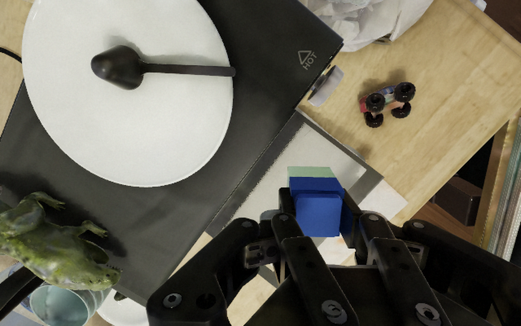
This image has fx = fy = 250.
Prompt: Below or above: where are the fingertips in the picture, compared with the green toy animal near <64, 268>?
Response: Above

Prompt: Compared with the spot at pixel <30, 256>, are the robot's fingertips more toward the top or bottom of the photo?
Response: Top

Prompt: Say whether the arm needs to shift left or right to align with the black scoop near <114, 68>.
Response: Left

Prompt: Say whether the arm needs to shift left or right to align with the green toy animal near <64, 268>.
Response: Left

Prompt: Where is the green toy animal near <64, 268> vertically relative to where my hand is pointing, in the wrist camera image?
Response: 81 millimeters down

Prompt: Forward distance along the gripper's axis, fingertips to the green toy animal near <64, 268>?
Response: 25 millimeters

